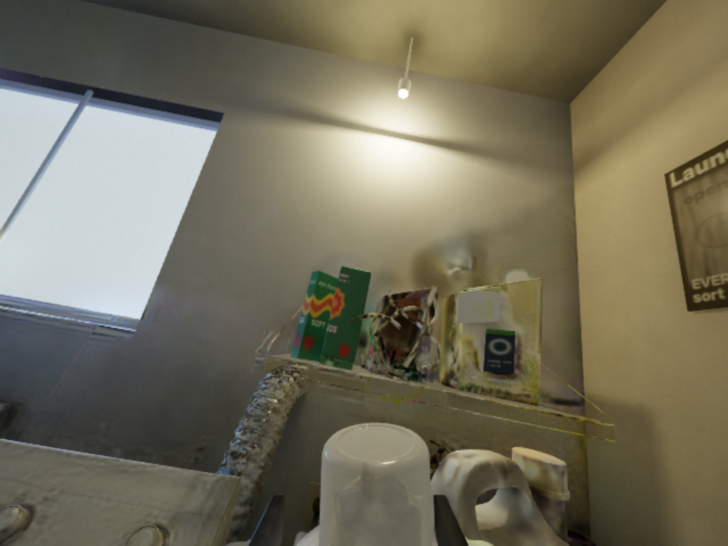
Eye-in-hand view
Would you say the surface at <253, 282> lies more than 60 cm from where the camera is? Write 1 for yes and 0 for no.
1

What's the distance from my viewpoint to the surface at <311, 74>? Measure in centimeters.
110.1 cm

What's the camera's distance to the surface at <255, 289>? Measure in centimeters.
83.9 cm

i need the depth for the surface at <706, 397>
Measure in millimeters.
563 mm

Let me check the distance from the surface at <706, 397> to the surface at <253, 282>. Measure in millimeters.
1121 mm

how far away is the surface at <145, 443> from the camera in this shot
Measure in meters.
0.705 m

